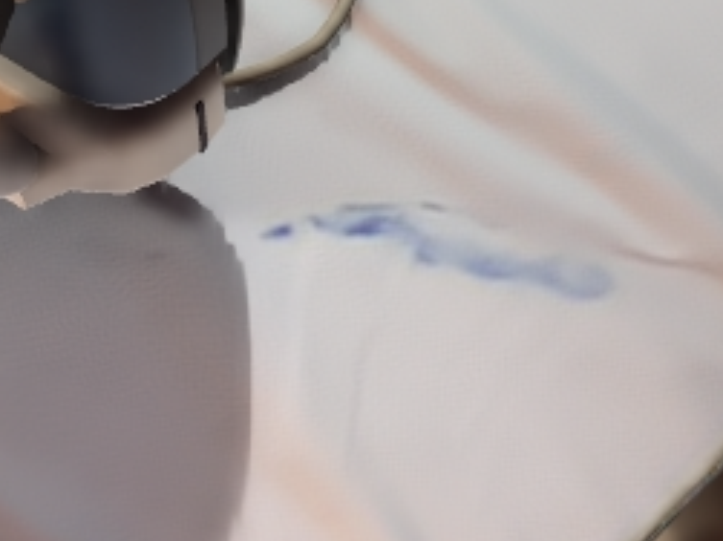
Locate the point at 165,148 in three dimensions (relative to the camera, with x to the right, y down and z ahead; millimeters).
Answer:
(-52, -32, 389)

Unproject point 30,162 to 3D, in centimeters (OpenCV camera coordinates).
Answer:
(-8.6, -2.8, 38.1)

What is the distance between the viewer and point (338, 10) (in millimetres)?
479

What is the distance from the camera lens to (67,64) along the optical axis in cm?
35.8

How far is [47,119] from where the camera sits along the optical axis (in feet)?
1.24

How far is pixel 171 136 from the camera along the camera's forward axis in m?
0.39

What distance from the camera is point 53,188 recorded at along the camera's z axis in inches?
15.48

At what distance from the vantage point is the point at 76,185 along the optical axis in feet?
1.30

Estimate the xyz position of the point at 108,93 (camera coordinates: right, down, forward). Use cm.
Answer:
(-6.3, -4.4, 36.4)

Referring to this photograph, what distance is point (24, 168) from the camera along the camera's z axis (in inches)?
14.88

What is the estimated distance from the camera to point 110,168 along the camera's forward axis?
38.6 cm

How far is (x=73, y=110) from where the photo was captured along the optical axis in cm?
37.6
